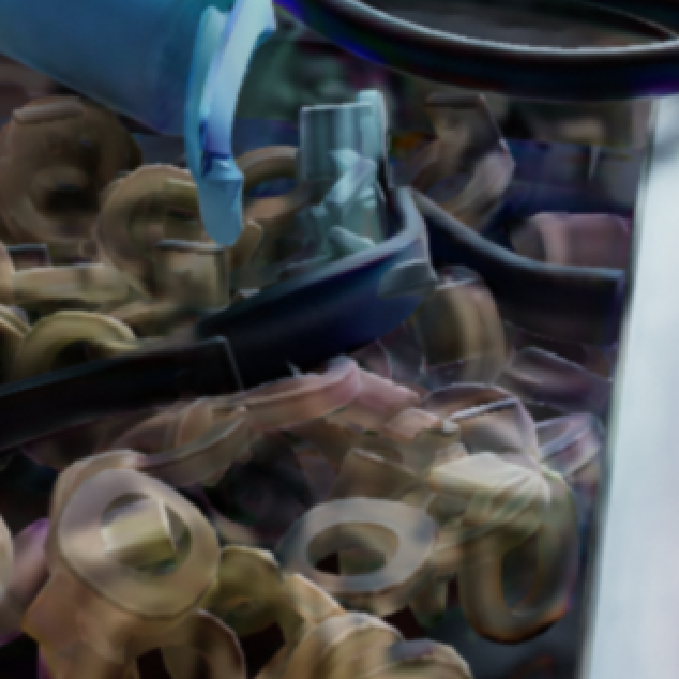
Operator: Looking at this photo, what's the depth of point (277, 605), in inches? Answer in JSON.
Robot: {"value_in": 9.6}
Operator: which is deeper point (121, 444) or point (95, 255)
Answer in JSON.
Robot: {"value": "point (95, 255)"}
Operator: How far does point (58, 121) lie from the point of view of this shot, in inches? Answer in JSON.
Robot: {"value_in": 12.6}
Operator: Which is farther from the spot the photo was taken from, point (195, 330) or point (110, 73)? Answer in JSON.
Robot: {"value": "point (110, 73)"}
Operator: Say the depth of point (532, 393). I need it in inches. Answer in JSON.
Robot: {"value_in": 12.0}
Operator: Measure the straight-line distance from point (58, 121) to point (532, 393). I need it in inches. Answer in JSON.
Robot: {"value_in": 3.6}
